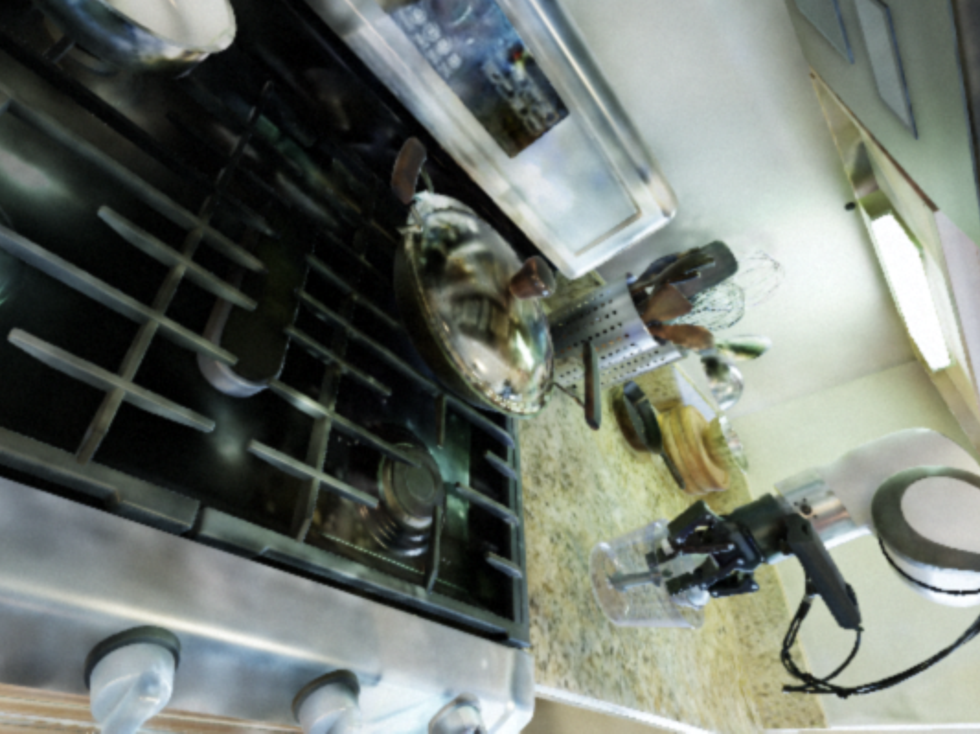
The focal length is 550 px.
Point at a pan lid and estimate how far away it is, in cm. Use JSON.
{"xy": [469, 304], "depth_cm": 53.6}
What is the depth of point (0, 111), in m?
0.358
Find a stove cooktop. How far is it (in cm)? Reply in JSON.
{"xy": [517, 619], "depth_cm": 56.4}
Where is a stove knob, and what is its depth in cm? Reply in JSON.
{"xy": [133, 694], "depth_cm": 28.8}
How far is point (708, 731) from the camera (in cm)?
82.3
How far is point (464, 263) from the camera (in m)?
0.552
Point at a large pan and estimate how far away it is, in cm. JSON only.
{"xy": [407, 157], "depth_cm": 51.4}
